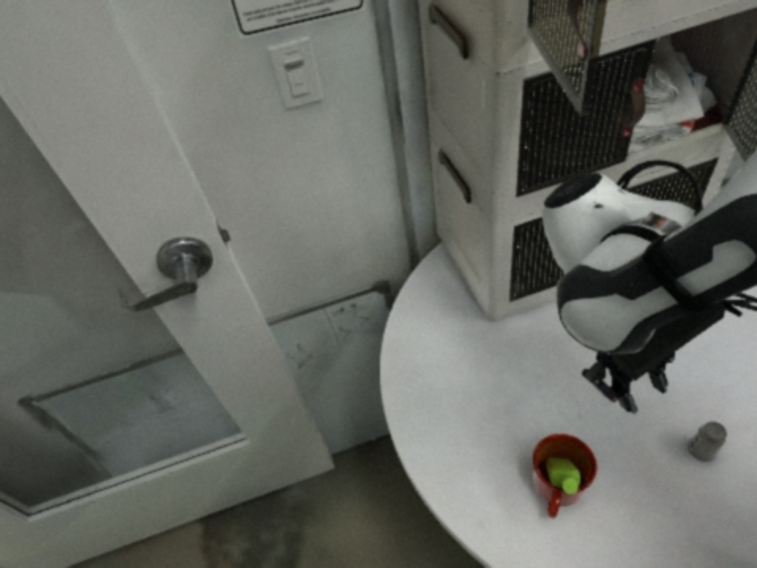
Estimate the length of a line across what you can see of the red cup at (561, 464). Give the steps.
Real size: about 10.6 cm
Endpoints: (549, 435), (577, 501)
Size in the image = sqrt((577 - 549)^2 + (501 - 435)^2) = 72 px
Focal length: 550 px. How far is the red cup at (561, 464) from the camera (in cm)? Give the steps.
Distance = focal length * real size / size in the image = 550 * 10.6 / 72 = 81.0 cm
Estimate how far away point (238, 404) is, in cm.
131.5
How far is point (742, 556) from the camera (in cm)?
78.6
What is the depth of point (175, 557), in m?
1.61
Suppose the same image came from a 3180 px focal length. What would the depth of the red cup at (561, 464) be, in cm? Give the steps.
Distance = focal length * real size / size in the image = 3180 * 10.6 / 72 = 468.2 cm
